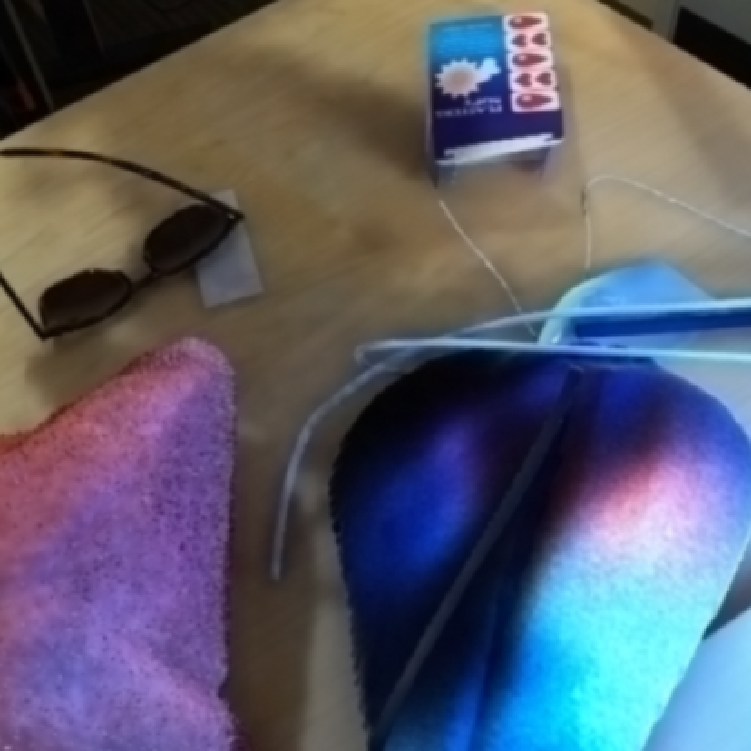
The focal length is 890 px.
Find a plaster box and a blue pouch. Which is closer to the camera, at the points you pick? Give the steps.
Plaster box: at (468, 124), depth ~ 50.9 cm
Blue pouch: at (488, 730), depth ~ 31.3 cm
Depths: 31.3 < 50.9
Closer to the camera: blue pouch
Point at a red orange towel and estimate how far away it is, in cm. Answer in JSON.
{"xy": [17, 572], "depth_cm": 27.7}
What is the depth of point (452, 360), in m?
0.43
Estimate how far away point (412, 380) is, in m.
0.43
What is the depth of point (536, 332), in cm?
47.1
